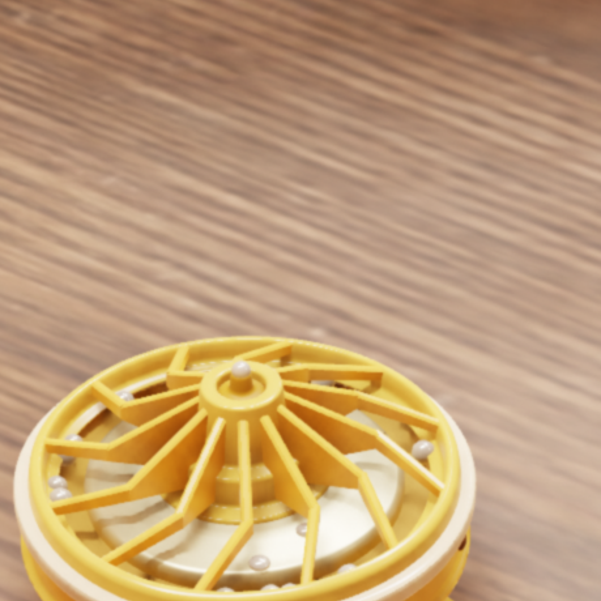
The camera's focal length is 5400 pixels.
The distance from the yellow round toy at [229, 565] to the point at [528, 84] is 13.4 cm.
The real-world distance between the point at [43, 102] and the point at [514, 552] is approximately 10.8 cm.
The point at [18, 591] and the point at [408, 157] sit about 9.6 cm from each other.
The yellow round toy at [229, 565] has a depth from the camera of 58.5 cm.
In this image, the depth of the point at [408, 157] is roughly 68.9 cm.
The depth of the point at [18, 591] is 62.2 cm.
